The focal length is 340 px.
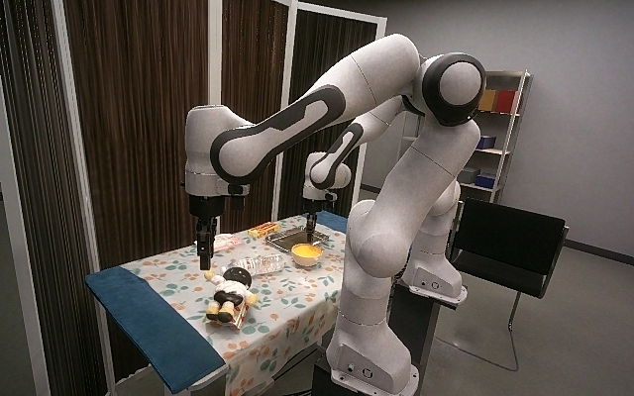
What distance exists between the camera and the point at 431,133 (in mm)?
649

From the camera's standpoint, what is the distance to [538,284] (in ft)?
5.986

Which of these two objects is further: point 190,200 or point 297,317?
point 297,317

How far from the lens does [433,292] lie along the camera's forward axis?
3.782ft

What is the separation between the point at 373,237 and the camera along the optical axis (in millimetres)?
624

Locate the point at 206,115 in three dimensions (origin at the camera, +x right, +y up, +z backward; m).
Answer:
(-0.209, 0.156, -0.642)

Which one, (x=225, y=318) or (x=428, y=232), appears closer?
(x=225, y=318)

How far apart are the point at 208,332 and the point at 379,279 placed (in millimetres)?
474

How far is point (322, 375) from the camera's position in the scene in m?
0.813

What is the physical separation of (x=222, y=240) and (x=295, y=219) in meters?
0.455

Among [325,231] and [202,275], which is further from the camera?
[325,231]

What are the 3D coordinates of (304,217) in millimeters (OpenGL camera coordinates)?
(-65, -101, -1770)

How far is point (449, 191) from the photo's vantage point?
1.044 metres

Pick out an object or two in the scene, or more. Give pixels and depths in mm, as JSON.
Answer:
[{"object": "plush doll", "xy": [231, 282], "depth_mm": 934}]

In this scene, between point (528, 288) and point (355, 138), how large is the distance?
4.502 feet

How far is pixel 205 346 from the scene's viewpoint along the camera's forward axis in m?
0.834

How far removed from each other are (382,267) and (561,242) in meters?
1.453

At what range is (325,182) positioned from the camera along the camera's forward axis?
1.148 metres
